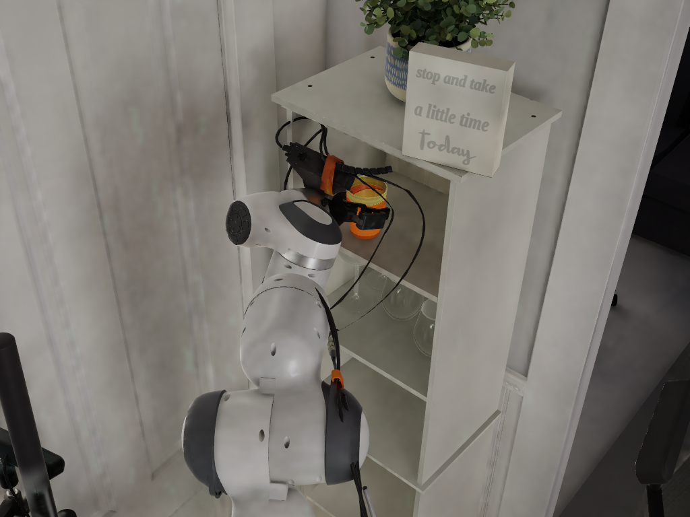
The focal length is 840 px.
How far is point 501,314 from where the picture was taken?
5.503 ft

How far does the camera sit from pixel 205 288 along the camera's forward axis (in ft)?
5.86

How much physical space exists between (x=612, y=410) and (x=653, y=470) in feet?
7.36

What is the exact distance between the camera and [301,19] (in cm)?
169.9

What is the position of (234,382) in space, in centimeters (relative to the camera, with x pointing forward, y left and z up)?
(201.9, 26.7, -29.7)

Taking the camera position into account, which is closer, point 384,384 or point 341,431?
point 341,431

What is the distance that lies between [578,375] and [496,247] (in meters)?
0.40

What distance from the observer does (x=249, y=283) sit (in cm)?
188.5

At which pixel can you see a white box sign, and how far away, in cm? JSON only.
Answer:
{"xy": [462, 81], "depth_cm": 119.8}

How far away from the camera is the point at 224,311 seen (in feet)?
6.15

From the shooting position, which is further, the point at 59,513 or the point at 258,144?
the point at 258,144

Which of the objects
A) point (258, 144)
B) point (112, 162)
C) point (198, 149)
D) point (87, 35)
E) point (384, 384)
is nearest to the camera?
point (87, 35)

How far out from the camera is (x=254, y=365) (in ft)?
3.20

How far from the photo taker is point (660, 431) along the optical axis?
1005 millimetres

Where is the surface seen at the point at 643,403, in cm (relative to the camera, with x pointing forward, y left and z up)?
(312.3, -111.0, -54.0)

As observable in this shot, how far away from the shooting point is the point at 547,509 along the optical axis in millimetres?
2000

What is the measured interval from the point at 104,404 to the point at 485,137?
3.035ft

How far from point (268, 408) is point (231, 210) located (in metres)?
0.43
